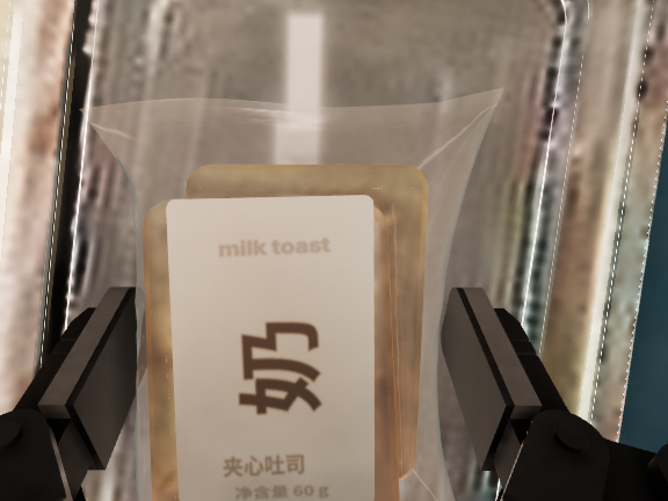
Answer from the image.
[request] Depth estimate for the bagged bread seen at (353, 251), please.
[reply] 99 mm
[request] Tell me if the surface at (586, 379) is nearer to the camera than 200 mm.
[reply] yep
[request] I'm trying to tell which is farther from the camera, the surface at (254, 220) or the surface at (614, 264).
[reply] the surface at (614, 264)
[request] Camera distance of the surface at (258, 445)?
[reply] 99 mm
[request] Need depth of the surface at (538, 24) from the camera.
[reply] 140 mm
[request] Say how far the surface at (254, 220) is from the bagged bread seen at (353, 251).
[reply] 23 mm
